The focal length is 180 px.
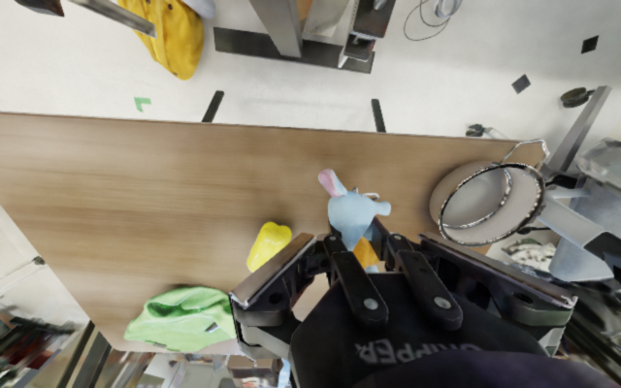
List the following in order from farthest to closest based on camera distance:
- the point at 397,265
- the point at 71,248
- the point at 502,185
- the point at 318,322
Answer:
the point at 71,248 → the point at 502,185 → the point at 397,265 → the point at 318,322

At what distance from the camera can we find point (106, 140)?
189 mm

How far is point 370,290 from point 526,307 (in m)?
0.058

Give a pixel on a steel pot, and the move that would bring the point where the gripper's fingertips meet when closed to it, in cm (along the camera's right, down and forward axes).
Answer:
(506, 196), offset (19.0, -2.7, 4.4)

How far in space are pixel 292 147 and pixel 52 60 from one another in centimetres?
127.0

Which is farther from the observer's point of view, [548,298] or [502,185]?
[502,185]

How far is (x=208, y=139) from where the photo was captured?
188 mm

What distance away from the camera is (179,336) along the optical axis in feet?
1.090

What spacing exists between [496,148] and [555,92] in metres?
1.084

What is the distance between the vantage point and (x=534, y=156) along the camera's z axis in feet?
0.636

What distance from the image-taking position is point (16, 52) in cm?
73.3

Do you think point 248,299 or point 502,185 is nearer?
point 248,299

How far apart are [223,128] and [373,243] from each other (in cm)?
17.9

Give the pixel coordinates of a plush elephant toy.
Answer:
(355, 229)

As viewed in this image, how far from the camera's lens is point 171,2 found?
1.927ft

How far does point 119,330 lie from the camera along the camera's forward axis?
340 millimetres

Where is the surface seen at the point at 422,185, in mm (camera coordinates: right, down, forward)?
(129, -9, 209)

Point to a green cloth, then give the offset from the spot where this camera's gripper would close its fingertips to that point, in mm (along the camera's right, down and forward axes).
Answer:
[185,329], offset (-258, 210, 155)

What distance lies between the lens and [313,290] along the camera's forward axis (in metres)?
0.289

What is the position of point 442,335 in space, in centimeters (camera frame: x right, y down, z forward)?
(4.4, 4.7, 6.1)
